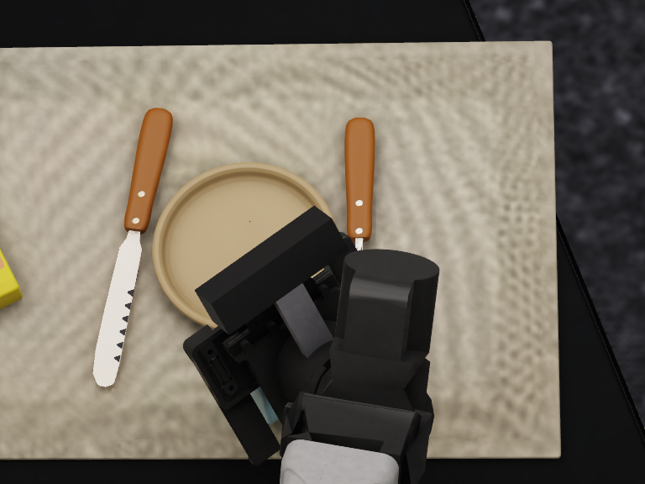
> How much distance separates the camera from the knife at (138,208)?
2.29 m
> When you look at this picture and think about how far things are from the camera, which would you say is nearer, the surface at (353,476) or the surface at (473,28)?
The surface at (353,476)
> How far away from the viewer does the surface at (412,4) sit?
2.35 m
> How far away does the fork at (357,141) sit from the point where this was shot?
2.30 m
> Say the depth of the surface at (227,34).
2.35 m
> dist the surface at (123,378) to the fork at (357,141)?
0.23 m
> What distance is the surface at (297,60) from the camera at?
2.34 m
